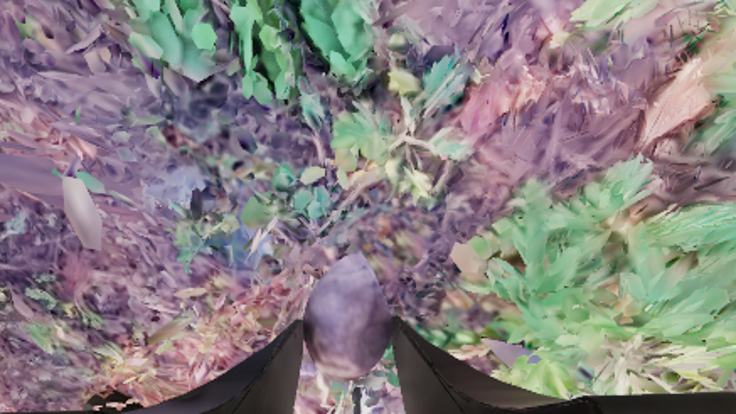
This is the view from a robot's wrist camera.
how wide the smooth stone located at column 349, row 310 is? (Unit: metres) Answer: About 0.045 metres
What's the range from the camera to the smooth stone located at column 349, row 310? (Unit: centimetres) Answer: About 12.7 centimetres
